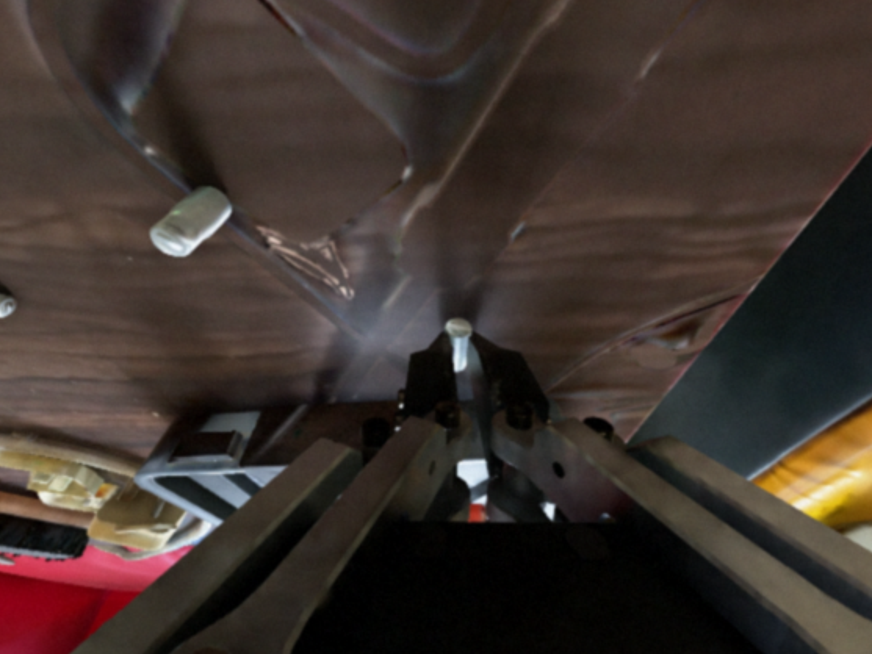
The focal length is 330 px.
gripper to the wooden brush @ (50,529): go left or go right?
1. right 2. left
2. left
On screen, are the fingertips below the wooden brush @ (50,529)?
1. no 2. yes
1. no
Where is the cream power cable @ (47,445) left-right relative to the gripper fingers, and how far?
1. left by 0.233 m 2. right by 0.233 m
1. left by 0.233 m
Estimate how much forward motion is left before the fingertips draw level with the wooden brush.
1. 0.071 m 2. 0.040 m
1. 0.071 m
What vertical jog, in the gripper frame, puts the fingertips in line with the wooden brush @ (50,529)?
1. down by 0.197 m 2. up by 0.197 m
1. down by 0.197 m
